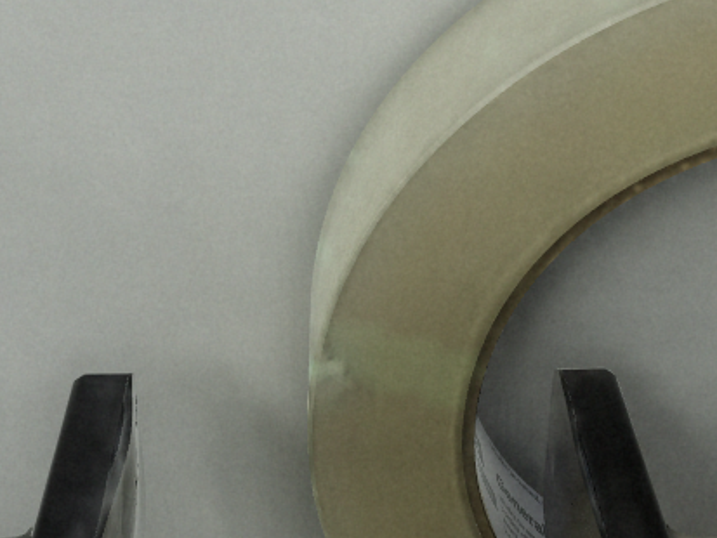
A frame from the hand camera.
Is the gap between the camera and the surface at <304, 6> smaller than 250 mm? yes
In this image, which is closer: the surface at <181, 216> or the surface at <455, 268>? surface at <455, 268>
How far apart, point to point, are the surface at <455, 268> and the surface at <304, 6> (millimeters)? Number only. 37
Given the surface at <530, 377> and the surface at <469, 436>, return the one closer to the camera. surface at <469, 436>
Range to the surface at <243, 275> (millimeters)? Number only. 188
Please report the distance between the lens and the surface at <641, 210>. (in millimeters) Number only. 185
